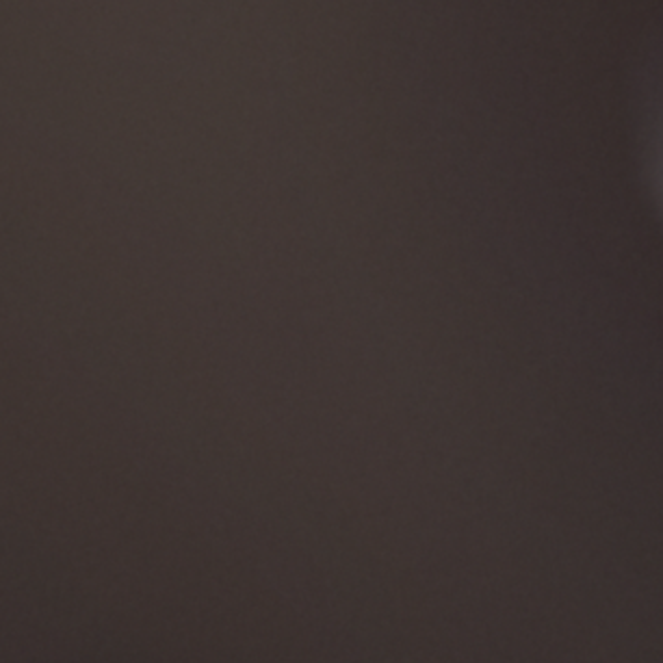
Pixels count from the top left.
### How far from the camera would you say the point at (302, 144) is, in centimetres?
10.7

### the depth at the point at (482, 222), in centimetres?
10.2

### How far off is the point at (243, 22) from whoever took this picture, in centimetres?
10.1

